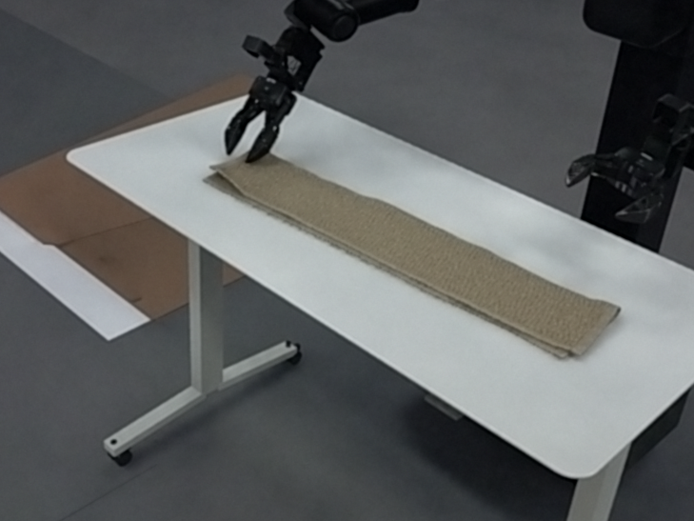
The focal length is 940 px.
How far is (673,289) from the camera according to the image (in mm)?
1584

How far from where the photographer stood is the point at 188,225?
1.65 meters

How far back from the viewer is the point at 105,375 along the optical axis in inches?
97.89

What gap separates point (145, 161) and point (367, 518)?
0.95m

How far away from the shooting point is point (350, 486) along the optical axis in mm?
2221

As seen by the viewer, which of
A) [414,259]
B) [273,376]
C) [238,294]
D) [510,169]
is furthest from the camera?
[510,169]

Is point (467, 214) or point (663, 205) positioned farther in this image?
point (663, 205)

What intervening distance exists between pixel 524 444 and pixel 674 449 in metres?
1.33

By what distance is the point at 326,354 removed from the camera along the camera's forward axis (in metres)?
2.62

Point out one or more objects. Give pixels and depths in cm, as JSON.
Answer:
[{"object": "brown towel", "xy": [390, 246], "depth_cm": 162.2}]

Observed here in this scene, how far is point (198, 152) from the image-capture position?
6.210ft

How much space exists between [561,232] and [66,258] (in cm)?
175.7

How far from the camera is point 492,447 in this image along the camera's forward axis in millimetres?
2362

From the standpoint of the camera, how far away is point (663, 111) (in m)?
1.57

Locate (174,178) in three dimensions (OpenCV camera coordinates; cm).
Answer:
(-33.1, -15.7, 179.3)

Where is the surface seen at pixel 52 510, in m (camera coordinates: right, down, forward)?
(-0.661, 0.560, 2.099)

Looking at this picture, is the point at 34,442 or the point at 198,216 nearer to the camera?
the point at 198,216

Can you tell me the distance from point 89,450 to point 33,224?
108.5 centimetres
